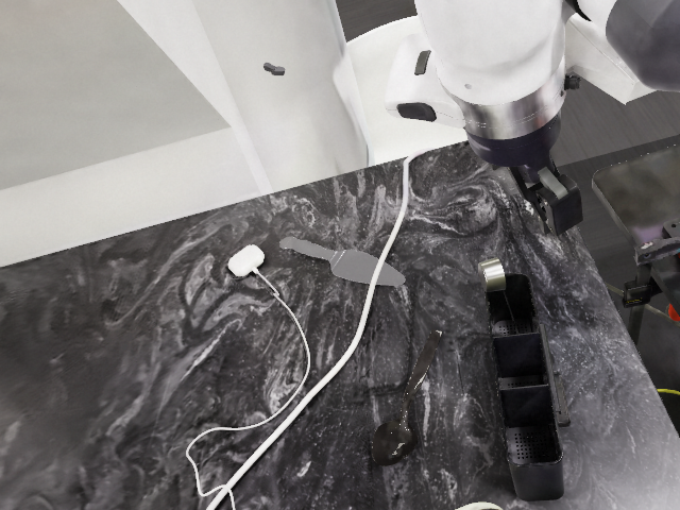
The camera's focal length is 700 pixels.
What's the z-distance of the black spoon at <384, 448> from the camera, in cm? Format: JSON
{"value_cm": 90.1}
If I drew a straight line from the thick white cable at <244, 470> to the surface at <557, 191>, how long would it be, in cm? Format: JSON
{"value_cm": 59.4}
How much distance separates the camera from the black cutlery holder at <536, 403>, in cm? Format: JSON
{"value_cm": 82.8}
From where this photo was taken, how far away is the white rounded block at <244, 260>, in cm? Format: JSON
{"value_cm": 115.7}
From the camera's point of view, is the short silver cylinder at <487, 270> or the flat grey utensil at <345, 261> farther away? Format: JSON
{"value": "flat grey utensil"}
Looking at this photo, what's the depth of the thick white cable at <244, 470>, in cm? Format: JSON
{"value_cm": 93.3}
